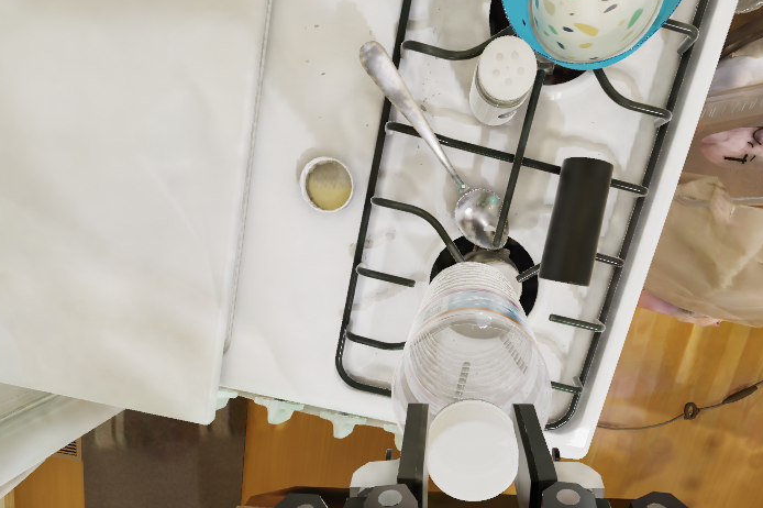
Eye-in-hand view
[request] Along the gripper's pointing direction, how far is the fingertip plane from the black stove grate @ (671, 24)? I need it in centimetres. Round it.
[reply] 27 cm.
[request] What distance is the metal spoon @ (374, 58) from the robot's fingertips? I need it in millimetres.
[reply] 278 mm.
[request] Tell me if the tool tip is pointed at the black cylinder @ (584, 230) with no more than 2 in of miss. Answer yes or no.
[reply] No.
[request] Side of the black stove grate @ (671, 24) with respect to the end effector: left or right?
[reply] Right.
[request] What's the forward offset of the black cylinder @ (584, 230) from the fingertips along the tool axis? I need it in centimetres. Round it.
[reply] 21 cm.
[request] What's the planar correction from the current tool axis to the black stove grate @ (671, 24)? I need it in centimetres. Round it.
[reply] Right by 15 cm, then up by 16 cm.
